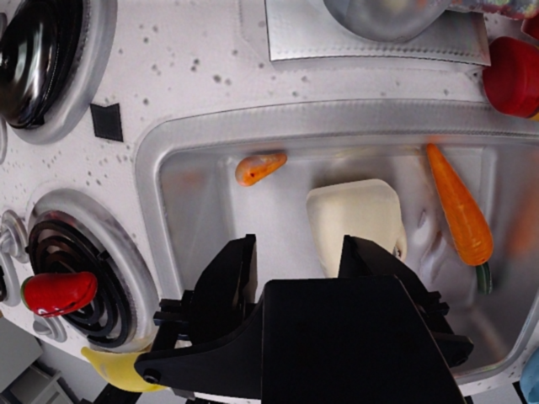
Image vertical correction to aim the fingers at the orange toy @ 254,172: Up
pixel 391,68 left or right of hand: Right
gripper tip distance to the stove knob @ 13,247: 25 centimeters
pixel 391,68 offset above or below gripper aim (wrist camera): Up: 8 centimeters
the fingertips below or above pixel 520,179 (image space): Below
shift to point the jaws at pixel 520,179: Right: 16 centimeters, up: 3 centimeters
